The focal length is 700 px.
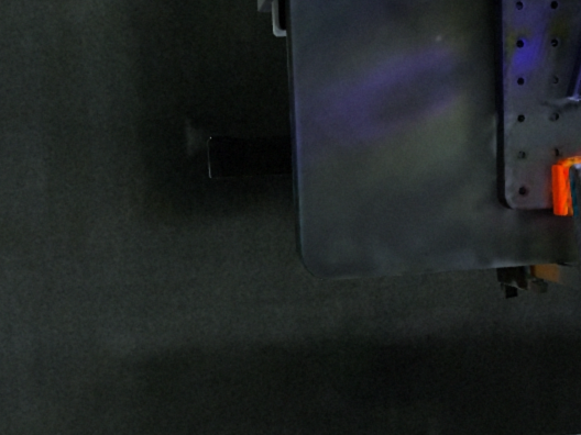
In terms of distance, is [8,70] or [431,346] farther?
[431,346]

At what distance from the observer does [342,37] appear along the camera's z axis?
0.47 meters

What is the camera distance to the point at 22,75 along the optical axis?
1226 millimetres

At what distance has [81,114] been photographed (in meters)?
1.25

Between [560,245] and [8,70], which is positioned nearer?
[560,245]

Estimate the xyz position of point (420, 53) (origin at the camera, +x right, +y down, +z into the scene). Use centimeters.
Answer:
(8.8, -11.1, 48.0)

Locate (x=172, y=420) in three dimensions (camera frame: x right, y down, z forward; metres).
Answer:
(-0.228, 0.392, 1.334)

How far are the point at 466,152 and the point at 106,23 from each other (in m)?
0.93

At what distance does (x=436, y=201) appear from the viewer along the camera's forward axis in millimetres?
492

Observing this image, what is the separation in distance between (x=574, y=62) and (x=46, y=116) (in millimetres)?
983

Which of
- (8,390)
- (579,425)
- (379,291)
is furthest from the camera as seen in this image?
(579,425)

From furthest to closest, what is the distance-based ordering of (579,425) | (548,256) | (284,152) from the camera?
1. (579,425)
2. (284,152)
3. (548,256)

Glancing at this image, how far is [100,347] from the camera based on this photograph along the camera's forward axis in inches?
50.91

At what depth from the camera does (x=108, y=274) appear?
1286 mm

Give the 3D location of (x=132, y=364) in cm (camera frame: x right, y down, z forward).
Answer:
(-29.9, 27.8, 130.9)

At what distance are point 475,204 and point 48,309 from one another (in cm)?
97.7

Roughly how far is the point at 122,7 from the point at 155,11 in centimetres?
5.9

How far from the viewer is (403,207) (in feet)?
1.60

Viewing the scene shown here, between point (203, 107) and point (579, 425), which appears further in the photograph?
point (579, 425)

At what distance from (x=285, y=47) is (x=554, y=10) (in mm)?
878

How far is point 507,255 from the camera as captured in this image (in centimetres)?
50.7

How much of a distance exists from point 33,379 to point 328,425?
58.0cm

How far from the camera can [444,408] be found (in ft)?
4.78
